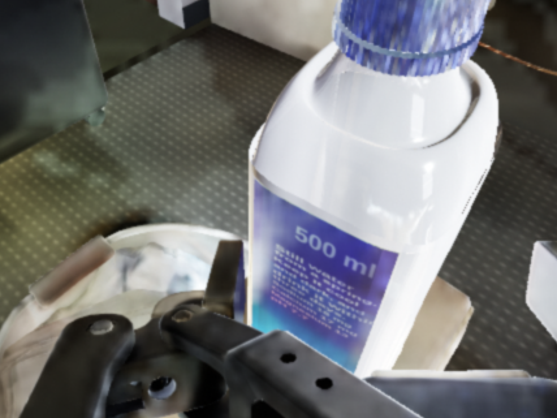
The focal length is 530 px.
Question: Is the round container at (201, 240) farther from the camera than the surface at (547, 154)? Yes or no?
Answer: No

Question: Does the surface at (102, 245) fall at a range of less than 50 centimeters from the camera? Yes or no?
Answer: No

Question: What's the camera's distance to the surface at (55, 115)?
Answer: 124.8 centimeters

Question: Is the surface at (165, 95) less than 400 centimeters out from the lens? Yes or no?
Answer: Yes

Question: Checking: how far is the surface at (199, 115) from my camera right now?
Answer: 146.0 centimeters

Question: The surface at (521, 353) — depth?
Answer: 100.4 centimeters

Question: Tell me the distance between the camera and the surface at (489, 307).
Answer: 106.8 centimeters

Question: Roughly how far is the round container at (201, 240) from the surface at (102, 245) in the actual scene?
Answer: 13.9 centimeters

